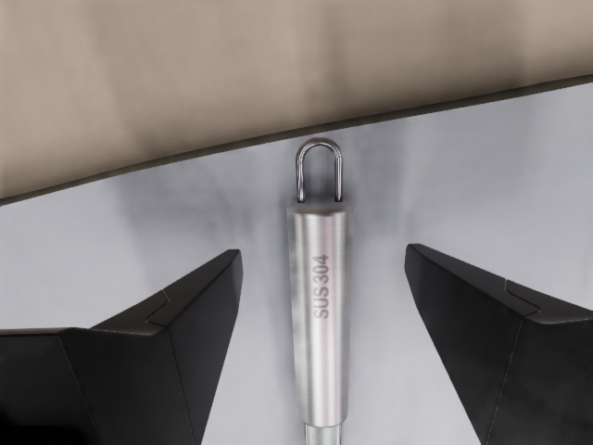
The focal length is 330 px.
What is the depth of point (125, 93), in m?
0.122
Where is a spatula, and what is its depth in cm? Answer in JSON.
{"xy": [317, 294], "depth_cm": 11.3}
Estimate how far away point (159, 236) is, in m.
0.124
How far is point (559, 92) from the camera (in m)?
0.099
